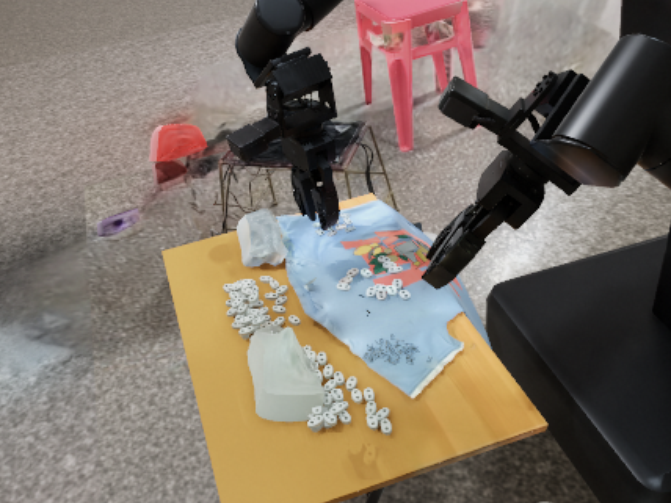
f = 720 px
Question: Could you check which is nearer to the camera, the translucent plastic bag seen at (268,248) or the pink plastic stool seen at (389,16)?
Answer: the translucent plastic bag

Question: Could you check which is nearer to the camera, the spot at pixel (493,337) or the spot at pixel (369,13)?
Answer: the spot at pixel (493,337)

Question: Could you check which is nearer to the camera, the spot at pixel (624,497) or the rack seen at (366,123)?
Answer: the spot at pixel (624,497)

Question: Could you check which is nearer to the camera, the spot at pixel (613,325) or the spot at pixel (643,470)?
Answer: the spot at pixel (643,470)

